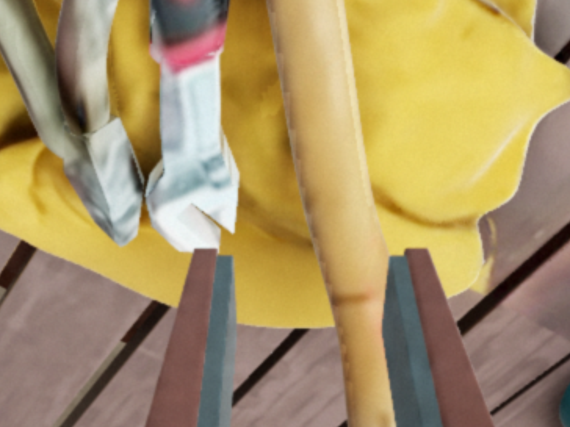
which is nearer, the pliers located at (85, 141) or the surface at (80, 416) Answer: The pliers located at (85, 141).
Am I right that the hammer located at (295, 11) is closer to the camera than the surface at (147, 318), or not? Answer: Yes.
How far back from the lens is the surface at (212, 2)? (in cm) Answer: 21.0 centimetres.
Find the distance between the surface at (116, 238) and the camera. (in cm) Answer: 25.9 centimetres.
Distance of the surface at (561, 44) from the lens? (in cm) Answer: 30.5 centimetres.
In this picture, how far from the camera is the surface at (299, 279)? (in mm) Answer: 306 millimetres.
